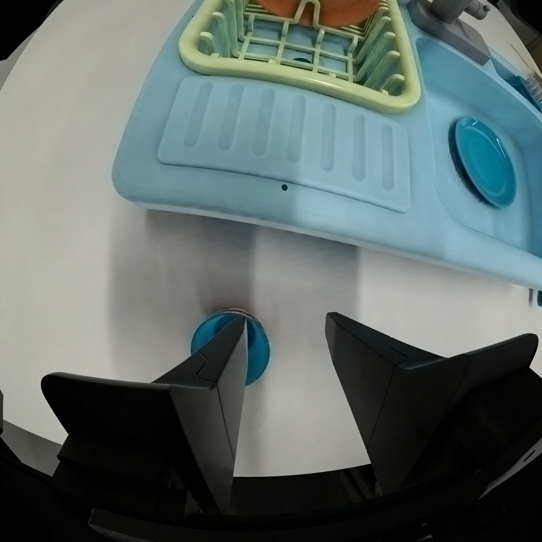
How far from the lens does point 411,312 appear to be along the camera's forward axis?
0.214m

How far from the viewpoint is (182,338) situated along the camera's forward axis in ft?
0.642

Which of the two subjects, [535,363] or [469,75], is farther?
[535,363]

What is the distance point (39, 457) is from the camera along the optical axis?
27.8cm

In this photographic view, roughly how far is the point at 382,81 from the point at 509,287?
0.278 metres

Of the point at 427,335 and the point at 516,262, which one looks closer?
the point at 516,262

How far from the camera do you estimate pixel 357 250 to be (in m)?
0.212

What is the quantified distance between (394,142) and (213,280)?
15.6 centimetres

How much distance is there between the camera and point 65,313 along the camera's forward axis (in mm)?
186

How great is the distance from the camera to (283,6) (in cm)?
14.2

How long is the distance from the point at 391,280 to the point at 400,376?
0.176 metres

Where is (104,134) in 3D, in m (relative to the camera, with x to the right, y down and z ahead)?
(-0.161, -0.132, 0.196)

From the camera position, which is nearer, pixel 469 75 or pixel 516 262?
pixel 516 262

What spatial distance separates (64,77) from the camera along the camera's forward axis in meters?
0.192

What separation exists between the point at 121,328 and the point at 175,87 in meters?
0.182

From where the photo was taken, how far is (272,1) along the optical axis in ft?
0.446

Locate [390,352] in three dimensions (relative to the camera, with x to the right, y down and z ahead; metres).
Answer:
(0.033, 0.022, 0.065)
